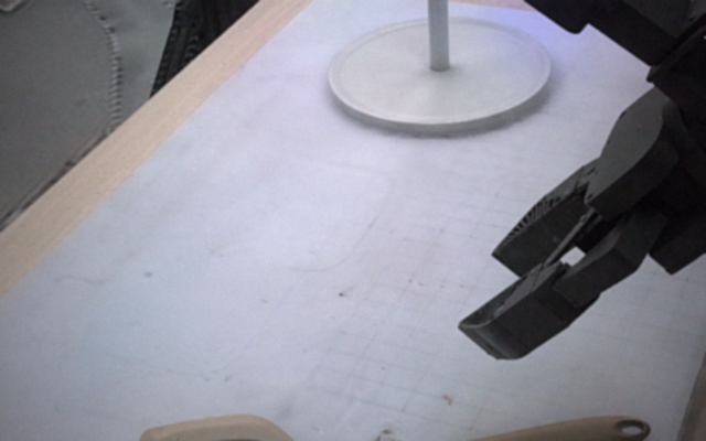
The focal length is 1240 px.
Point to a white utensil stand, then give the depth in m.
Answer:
(418, 88), 1.134 m

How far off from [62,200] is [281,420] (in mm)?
376

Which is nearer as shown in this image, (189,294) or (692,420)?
(692,420)

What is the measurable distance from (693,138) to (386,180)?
51.8 centimetres

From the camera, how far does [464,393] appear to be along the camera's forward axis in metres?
0.819

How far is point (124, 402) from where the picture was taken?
836 mm

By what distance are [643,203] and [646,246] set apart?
2.0 cm

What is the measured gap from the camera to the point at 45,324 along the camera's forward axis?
35.91 inches

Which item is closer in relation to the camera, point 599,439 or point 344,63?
point 599,439

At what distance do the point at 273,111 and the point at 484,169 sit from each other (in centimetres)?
22.0

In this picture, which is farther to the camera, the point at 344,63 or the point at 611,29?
the point at 344,63

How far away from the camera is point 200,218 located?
1.010m

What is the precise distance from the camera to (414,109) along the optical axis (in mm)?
1105

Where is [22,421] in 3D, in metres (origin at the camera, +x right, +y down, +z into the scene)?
(-0.221, 0.135, 0.829)

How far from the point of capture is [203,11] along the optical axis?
7.332ft

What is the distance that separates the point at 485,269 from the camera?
92.6 centimetres

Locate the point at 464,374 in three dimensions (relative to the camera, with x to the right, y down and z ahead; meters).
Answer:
(0.075, 0.104, 0.834)

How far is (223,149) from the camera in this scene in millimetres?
1096
